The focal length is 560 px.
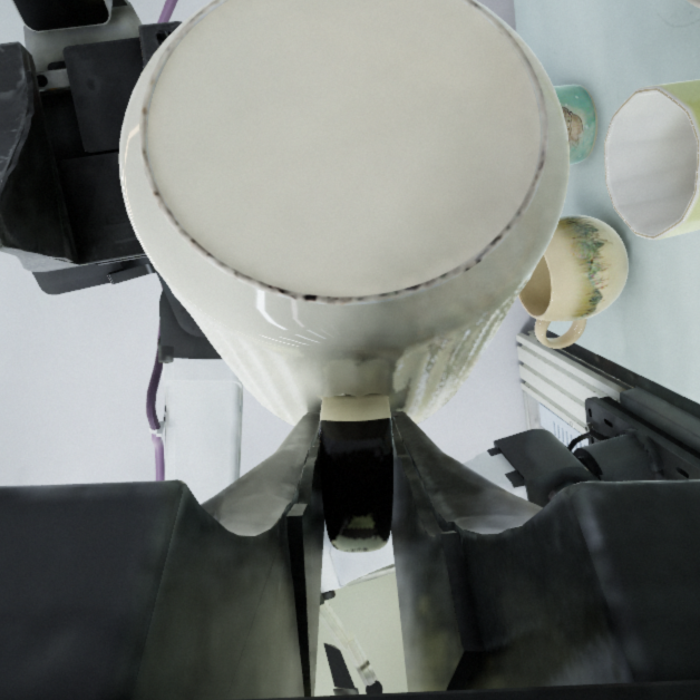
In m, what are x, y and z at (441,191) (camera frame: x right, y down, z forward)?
(0.016, -0.027, 0.096)

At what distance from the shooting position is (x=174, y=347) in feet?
1.252

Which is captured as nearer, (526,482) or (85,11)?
(85,11)

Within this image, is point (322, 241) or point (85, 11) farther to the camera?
point (85, 11)

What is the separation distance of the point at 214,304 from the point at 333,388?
3.4cm

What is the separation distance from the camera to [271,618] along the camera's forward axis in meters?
0.067

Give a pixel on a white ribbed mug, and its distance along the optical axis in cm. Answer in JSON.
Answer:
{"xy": [363, 128], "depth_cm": 10.0}

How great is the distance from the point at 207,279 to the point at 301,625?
0.193 ft

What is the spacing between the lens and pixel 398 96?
0.334 feet

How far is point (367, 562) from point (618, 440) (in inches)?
10.46

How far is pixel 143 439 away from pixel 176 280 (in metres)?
0.740

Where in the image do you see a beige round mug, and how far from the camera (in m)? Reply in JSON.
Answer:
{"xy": [569, 288], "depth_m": 0.501}

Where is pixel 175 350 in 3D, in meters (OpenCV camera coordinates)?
(-0.117, 0.000, 0.383)

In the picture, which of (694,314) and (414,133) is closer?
(414,133)

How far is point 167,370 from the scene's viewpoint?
0.389 m

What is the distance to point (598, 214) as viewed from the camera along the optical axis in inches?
21.98

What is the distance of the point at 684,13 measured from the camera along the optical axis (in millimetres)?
396

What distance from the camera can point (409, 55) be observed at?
0.104 meters

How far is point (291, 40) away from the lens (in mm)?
106
